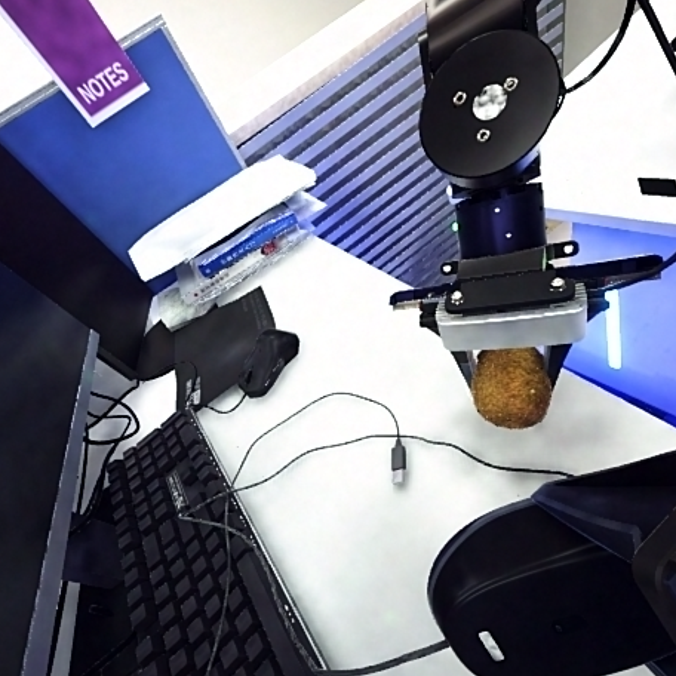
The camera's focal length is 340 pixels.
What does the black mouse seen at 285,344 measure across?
55 millimeters
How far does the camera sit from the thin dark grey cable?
317 millimeters
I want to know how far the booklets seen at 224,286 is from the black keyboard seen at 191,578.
523 millimeters
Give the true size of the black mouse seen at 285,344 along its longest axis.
111 millimeters
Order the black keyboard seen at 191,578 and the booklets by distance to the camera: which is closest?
the black keyboard
